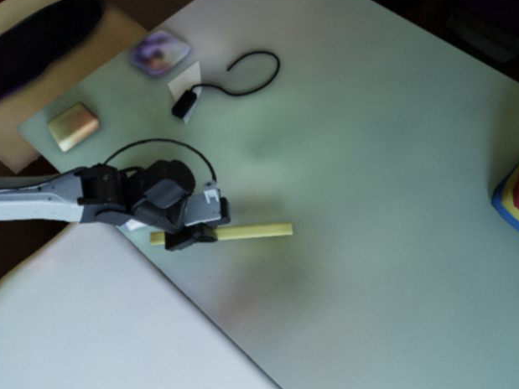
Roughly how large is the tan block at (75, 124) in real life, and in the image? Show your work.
Physical size ≈ 9.7 cm
Opposite edges: (54, 138), (92, 113)
Size in the image = √((92 - 54)² + (138 - 113)²) = 45 px
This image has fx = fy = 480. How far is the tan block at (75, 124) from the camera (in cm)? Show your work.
Distance = focal length · physical size / size in the image = 480 · 9.7 / 45 = 103.5 cm
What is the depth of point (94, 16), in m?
1.42
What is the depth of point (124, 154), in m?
1.03
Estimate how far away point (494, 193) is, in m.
1.00
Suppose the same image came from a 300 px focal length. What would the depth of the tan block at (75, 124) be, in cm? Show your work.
Distance = focal length · physical size / size in the image = 300 · 9.7 / 45 = 64.7 cm
